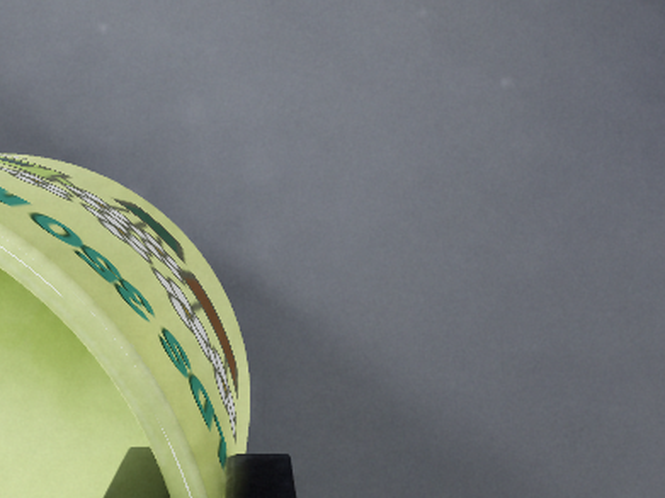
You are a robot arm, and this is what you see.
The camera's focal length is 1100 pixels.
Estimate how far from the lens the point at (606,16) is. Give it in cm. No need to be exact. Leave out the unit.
25
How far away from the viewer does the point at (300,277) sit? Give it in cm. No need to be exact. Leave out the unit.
25
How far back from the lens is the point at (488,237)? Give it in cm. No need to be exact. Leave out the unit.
25
